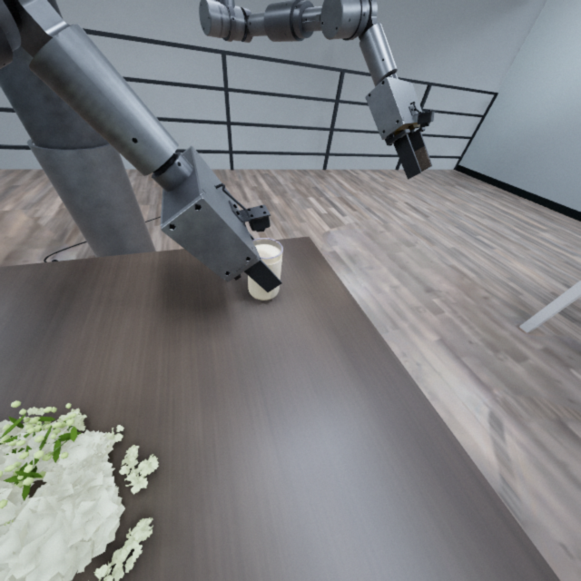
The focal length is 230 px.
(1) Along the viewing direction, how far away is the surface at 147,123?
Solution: 18 cm.
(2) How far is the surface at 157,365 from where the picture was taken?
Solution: 28 cm.
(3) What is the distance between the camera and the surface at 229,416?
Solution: 25 cm.
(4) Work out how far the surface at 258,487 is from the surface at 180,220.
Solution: 24 cm.
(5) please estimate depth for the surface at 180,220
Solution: 18 cm.
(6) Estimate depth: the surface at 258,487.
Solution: 21 cm.
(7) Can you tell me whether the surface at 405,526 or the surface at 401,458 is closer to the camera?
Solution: The surface at 405,526.
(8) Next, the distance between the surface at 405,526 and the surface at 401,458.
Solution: 5 cm.
